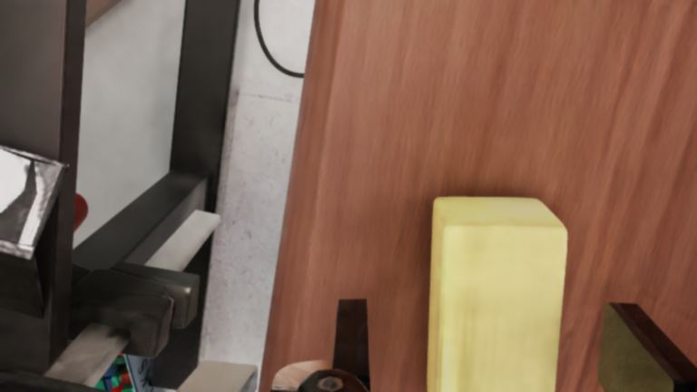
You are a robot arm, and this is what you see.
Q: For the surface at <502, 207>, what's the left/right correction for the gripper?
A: 0.6 centimetres to the right
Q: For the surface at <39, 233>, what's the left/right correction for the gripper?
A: 13.7 centimetres to the left
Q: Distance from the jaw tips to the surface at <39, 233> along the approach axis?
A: 5.4 centimetres
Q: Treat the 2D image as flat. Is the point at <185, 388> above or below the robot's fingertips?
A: below
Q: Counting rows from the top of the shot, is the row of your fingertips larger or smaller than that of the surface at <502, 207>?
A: larger
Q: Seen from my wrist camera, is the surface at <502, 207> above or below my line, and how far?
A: 2.8 centimetres up
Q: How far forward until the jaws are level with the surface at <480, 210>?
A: 0.9 centimetres
